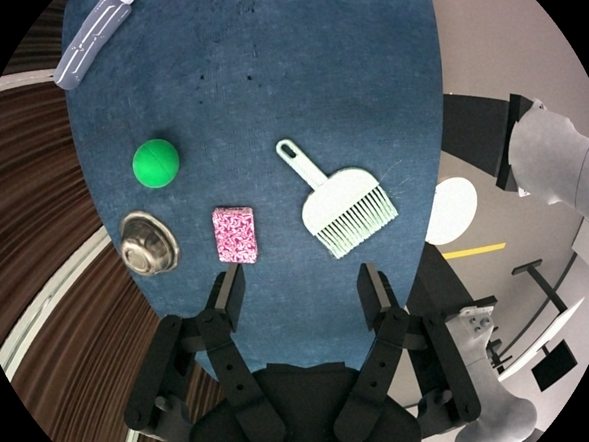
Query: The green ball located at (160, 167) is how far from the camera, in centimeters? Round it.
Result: 23
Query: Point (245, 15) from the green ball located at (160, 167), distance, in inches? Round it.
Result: 8
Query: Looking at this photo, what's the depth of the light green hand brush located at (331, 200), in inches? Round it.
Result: 12
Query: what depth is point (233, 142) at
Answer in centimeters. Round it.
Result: 27
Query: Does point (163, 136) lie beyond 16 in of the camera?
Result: no
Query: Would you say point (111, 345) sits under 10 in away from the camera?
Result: no
